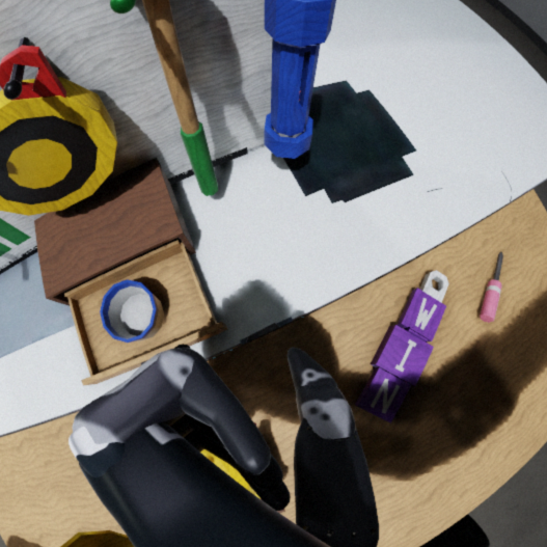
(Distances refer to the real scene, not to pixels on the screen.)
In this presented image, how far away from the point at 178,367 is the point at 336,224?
0.237 metres

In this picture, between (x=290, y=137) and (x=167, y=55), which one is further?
(x=290, y=137)

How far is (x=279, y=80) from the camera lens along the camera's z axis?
17.5 cm

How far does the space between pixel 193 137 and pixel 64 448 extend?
30.1 centimetres

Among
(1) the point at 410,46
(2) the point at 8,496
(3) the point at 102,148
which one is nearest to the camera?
(3) the point at 102,148

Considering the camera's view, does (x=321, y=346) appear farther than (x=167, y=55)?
Yes

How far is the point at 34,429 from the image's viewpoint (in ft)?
0.765

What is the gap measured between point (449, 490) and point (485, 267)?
0.230 metres

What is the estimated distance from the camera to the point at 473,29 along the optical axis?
1.338ft

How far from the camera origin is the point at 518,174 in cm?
31.7

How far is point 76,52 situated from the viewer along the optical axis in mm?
126

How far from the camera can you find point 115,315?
0.246m

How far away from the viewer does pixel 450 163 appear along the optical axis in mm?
315

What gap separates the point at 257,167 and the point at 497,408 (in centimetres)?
34.7

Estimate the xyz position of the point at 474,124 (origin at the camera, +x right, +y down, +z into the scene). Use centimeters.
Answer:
(27.0, -19.6, 33.5)

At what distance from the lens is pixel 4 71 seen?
89 mm

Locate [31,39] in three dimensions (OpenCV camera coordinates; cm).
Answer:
(-13.0, -12.2, 10.2)

